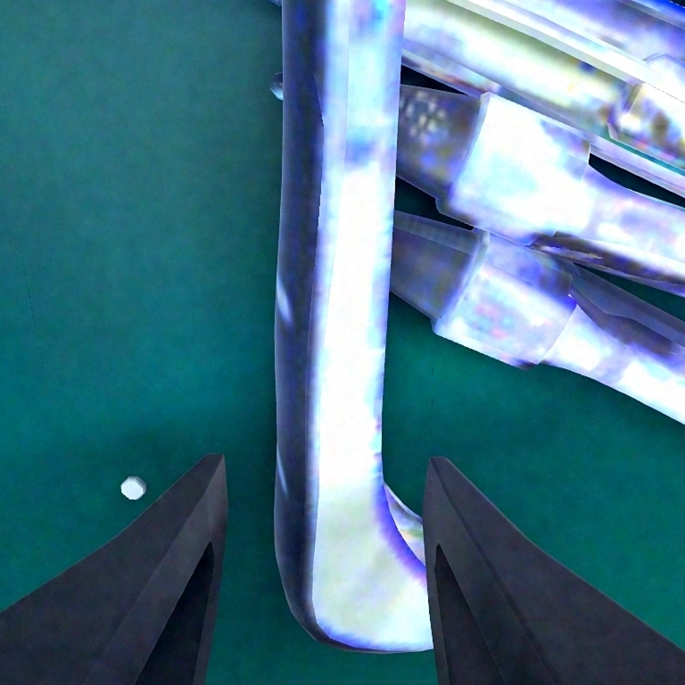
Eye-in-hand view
Question: the move, not forward, that aims the claw at the spot at (563, 33)? A rough figure will do. Spell it out.
Answer: right by one inch and up by three inches

Question: Can you confirm the jaws are lined up with the spot at (288, 91) to within 1 inch? (yes/no)
Answer: no

Question: Where does the spot at (540, 162) sit, left or right, with respect to the gripper?
Answer: right

Question: How far does the camera sit from the spot at (540, 162)? A rough figure will do. Spell it out.
Answer: four inches

